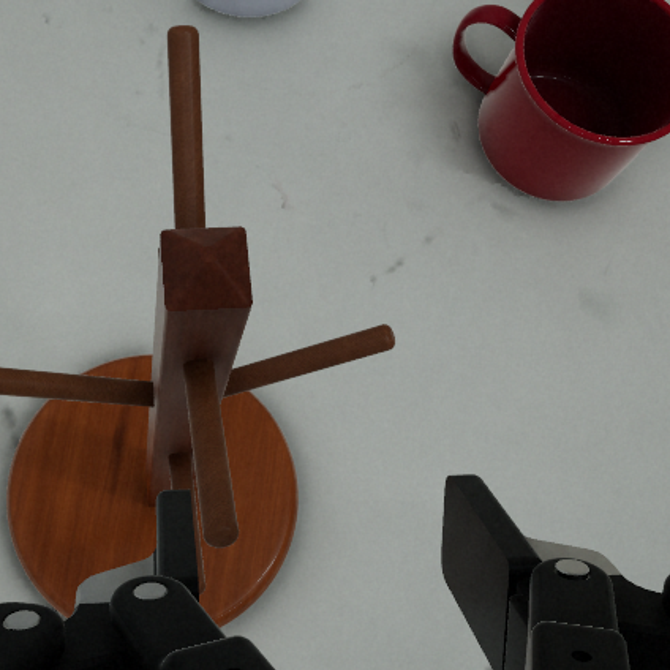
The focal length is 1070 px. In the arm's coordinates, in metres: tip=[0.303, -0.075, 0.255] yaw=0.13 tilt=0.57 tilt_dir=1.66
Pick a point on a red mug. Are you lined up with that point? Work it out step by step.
Red mug: at (545, 146)
Where the gripper would land: (206, 610)
Error right in the image ≈ 0.190 m
Error up in the image ≈ 0.233 m
Image right, in the arm's axes = (cos(yaw), sin(yaw)) = (cos(0.13), sin(0.13)) = (0.992, 0.130)
Image up, in the arm's axes = (-sin(yaw), cos(yaw)) = (-0.130, 0.992)
Move = error right × image right + error up × image up = 0.190 × (0.992, 0.130) + 0.233 × (-0.130, 0.992) = (0.158, 0.256) m
New position = tip + move = (0.303, -0.075) + (0.158, 0.256) = (0.461, 0.181) m
Length of the move = √(0.158² + 0.256²) = 0.301 m
Lined up (within 0.02 m)? 0.301 ≥ 0.02, so no
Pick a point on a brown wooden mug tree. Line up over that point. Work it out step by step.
Brown wooden mug tree: at (248, 504)
Where the gripper would land: (206, 610)
Error right in the image ≈ 0.024 m
Error up in the image ≈ 0.051 m
Image right, in the arm's axes = (cos(yaw), sin(yaw)) = (cos(0.13), sin(0.13)) = (0.992, 0.130)
Image up, in the arm's axes = (-sin(yaw), cos(yaw)) = (-0.130, 0.992)
Move = error right × image right + error up × image up = 0.024 × (0.992, 0.130) + 0.051 × (-0.130, 0.992) = (0.017, 0.054) m
New position = tip + move = (0.303, -0.075) + (0.017, 0.054) = (0.320, -0.021) m
Length of the move = √(0.017² + 0.054²) = 0.057 m
Lined up before moving (within 0.02 m)? 0.057 ≥ 0.02, so no
